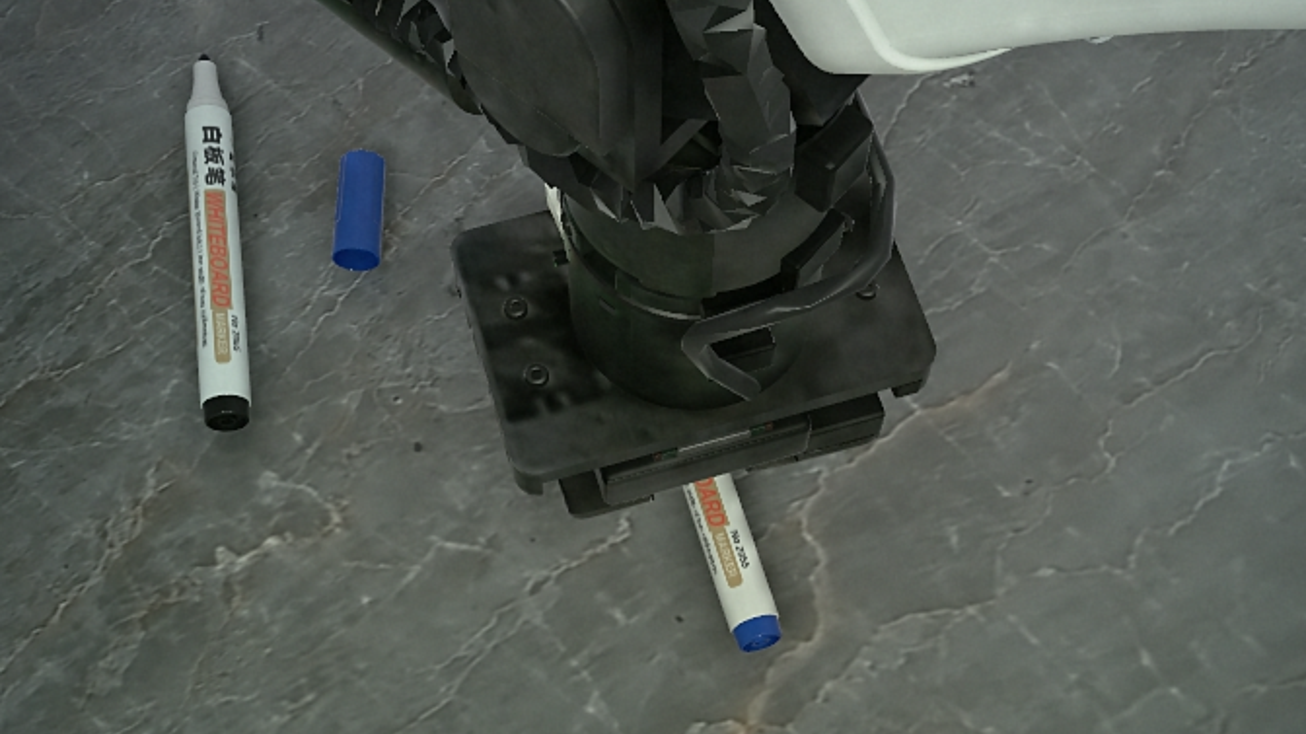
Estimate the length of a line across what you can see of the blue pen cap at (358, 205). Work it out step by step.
True span ≈ 3.6 cm
Opposite edges: (355, 270), (362, 150)
Span in the image = √((362 − 355)² + (270 − 150)²) = 120 px
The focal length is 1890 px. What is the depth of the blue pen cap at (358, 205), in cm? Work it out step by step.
Depth = focal length × true span ÷ span in the image = 1890 × 3.6 ÷ 120 = 56.7 cm
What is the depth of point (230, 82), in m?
0.588
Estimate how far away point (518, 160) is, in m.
0.581
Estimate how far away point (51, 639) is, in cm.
51.3
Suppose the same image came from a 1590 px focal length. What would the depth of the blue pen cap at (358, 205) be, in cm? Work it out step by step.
Depth = focal length × true span ÷ span in the image = 1590 × 3.6 ÷ 120 = 47.7 cm
